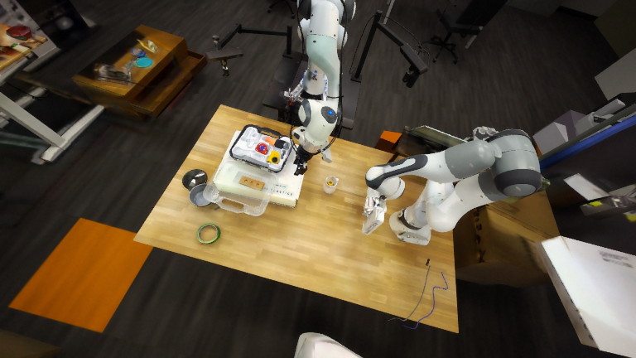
the clear plastic container near (252, 198) / the moulded plastic tray near (239, 151) distance (inches) = 10
the moulded plastic tray near (239, 151) camera depth (inches) = 46
pixel (352, 215) or pixel (228, 248) in front = pixel (228, 248)
the clear plastic container near (252, 198) z-depth (inches) = 43
depth to pixel (441, 290) (inches) = 44
